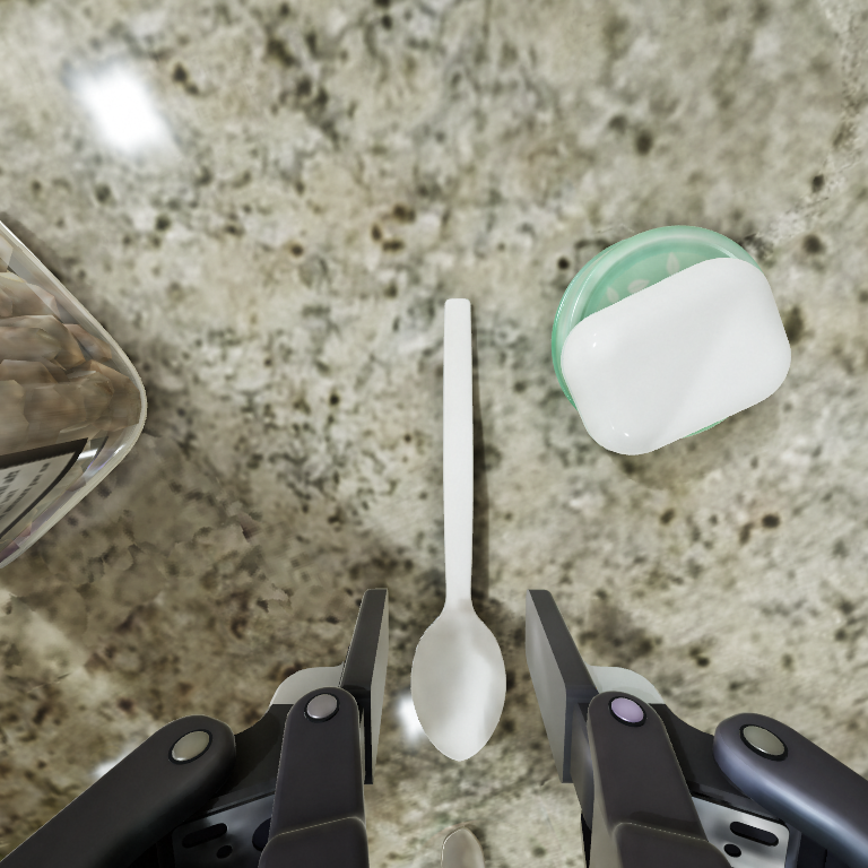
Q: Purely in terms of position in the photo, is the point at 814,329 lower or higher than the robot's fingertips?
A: Higher.
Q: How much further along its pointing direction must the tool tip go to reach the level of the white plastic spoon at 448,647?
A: 1.7 inches.
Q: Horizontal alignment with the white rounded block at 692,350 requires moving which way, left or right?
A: Right.
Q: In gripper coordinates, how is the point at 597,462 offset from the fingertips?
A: Right: 2.2 inches, up: 1.4 inches, forward: 1.8 inches.
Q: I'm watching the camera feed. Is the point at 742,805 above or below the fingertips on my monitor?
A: Below.
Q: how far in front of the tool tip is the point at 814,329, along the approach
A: 1.8 inches.
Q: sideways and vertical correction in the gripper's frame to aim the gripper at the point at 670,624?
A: Right: 3.5 inches, down: 1.3 inches.
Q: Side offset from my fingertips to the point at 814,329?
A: Right: 5.1 inches.
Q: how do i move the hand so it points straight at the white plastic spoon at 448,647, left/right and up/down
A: Left: 0.0 inches, down: 1.6 inches.
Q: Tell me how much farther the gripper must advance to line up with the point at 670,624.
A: 1.8 inches.
